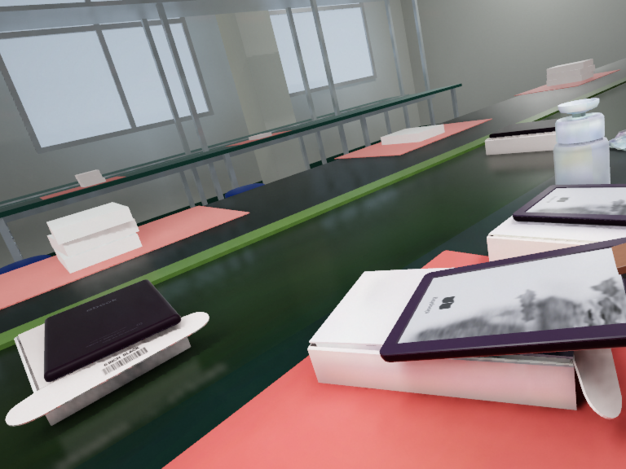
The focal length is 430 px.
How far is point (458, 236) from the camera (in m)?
0.547
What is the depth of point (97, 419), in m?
0.349
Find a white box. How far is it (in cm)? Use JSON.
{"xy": [166, 346], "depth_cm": 38.6}
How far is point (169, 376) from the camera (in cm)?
38.6
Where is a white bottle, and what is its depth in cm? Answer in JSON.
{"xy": [584, 143], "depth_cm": 48.8}
